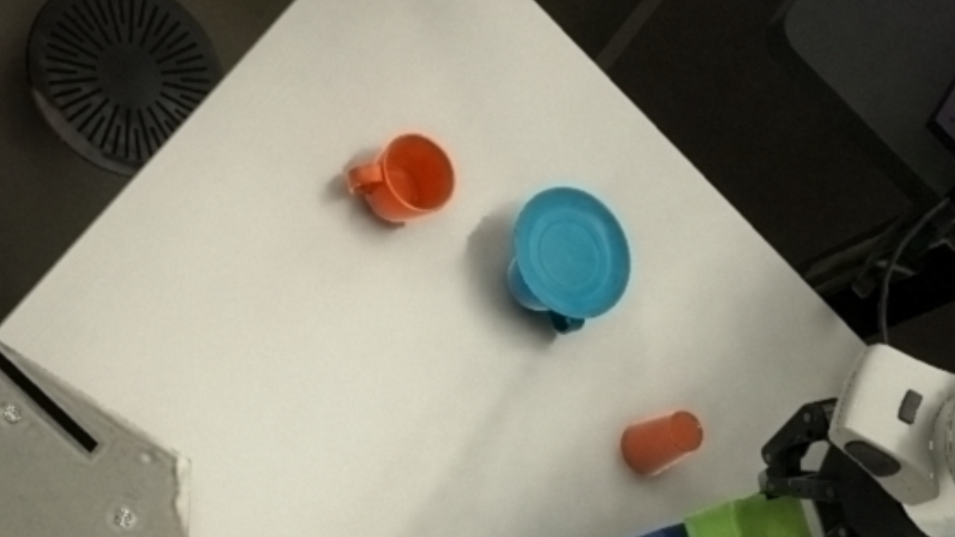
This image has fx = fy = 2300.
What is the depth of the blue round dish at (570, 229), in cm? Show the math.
Real size ≈ 9.7 cm
Edge pixels: (572, 187), (572, 316)
Size in the image = 316 - 187 = 129 px
Distance = focal length × real size / size in the image = 2300 × 9.7 / 129 = 172.9 cm
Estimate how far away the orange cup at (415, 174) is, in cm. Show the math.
Real size ≈ 6.6 cm
Edge pixels: (370, 206), (447, 153)
Size in the image = √((447 - 370)² + (206 - 153)²) = 93 px
Distance = focal length × real size / size in the image = 2300 × 6.6 / 93 = 163.2 cm
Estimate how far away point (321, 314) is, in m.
1.603
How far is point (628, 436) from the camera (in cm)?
168.6
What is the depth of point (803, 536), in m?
1.453
